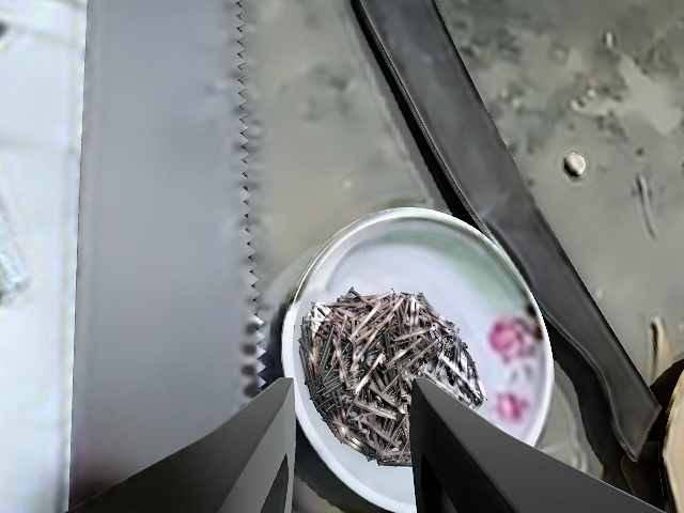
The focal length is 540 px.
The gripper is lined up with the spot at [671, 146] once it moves 17.5 cm to the right and 1.6 cm up.
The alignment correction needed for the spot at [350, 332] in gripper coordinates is 0.1 cm to the right and 3.3 cm down.
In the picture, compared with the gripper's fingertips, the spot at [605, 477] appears lower.
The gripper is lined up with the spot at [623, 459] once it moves 12.2 cm to the right and 10.3 cm down.
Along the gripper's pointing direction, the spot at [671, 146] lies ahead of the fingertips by 20.2 cm.
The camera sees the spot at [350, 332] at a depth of 19.8 cm.
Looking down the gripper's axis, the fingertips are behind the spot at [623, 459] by 10.1 cm.
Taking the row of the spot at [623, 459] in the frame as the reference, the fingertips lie above it.
